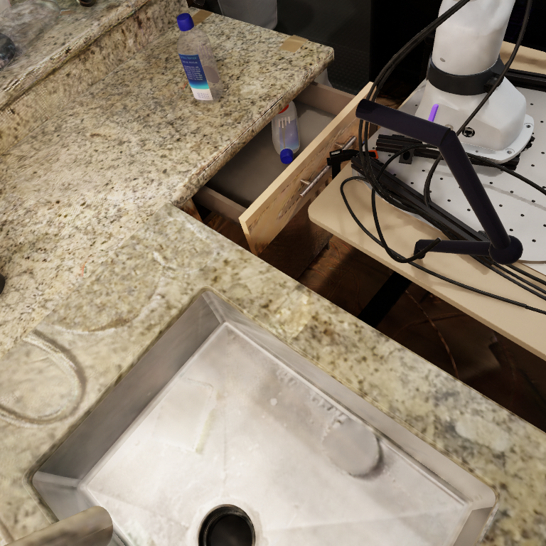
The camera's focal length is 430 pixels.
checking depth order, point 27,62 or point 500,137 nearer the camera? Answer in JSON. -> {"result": "point 500,137"}
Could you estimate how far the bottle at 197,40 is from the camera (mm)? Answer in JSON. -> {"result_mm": 861}
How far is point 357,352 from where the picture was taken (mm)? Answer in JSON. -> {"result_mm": 615}
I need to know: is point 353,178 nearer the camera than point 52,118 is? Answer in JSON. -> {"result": true}
